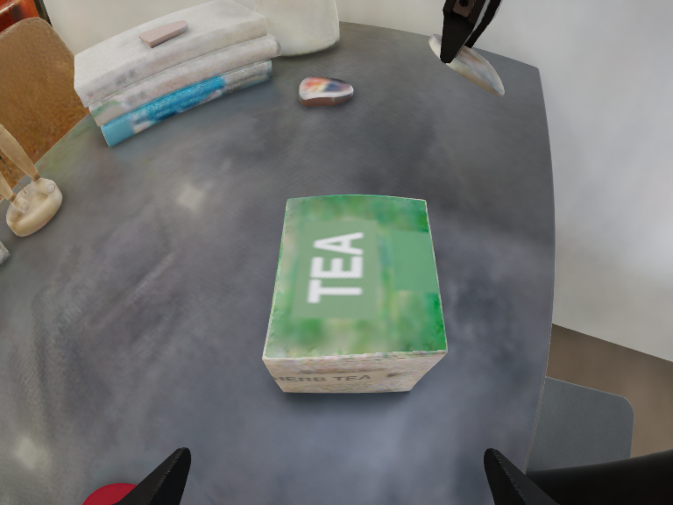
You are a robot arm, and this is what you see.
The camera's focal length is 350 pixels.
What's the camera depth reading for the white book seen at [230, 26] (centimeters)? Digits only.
32
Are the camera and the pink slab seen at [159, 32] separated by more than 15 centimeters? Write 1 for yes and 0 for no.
1
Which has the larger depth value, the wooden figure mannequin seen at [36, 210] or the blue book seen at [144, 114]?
blue book
